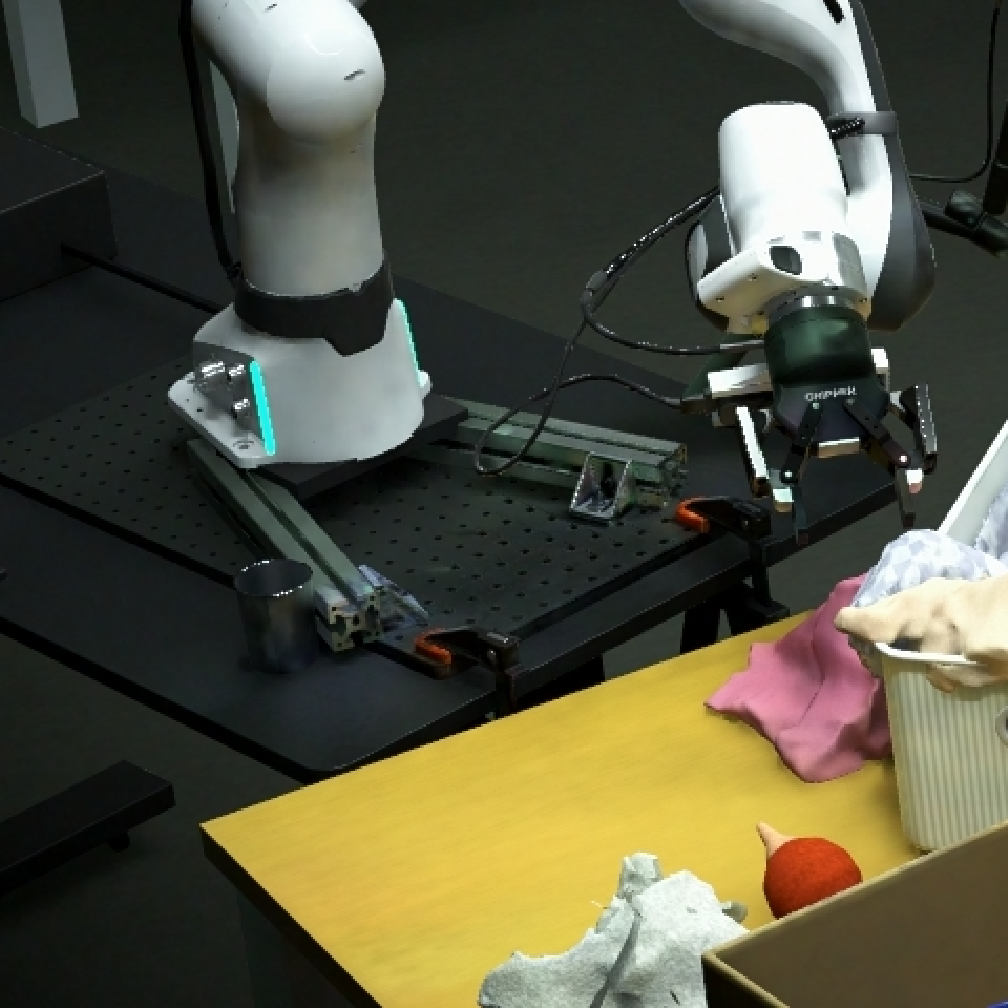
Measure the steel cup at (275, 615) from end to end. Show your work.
Actual span: about 8.9 cm
Opposite edges: (271, 558), (281, 673)
Apparent span = sqrt((281 - 271)^2 + (673 - 558)^2) = 115 px
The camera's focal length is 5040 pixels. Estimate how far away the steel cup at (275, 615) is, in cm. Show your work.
Distance = focal length * actual span / apparent span = 5040 * 8.9 / 115 = 390.1 cm
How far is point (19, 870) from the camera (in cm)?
486.2
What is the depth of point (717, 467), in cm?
400.1
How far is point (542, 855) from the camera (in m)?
3.496
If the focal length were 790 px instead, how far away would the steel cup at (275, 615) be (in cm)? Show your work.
Distance = focal length * actual span / apparent span = 790 * 8.9 / 115 = 61.1 cm
